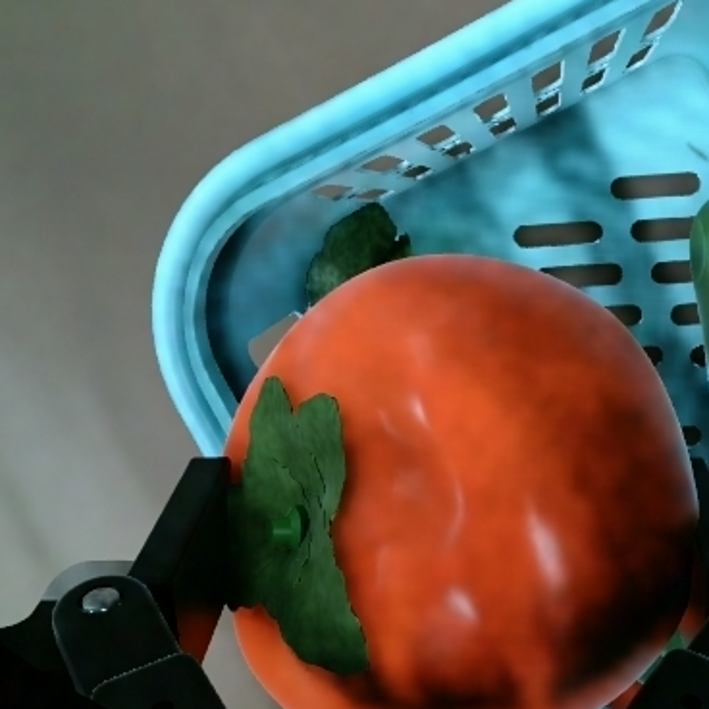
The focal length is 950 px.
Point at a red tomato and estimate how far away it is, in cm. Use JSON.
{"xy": [370, 521], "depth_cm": 13.5}
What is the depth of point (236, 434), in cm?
17.1
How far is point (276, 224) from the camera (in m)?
0.249
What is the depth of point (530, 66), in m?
0.218
